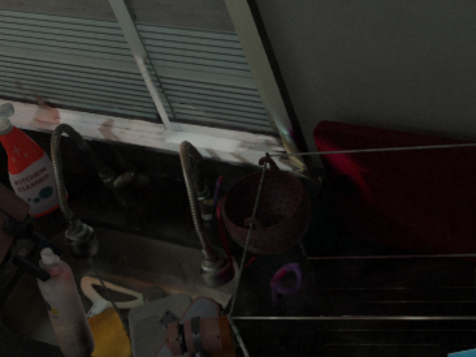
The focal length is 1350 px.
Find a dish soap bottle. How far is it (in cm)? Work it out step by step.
Position in the image: (69, 301)
Opposite edges: (50, 317), (83, 307)
Apparent span = sqrt((83 - 50)^2 + (317 - 307)^2) = 34 px
Physical span ≈ 5.9 cm
Depth = focal length * physical span / apparent span = 1350 * 5.9 / 34 = 234.3 cm
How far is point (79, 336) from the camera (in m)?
2.369
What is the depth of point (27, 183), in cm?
270.2
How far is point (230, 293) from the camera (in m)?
2.608
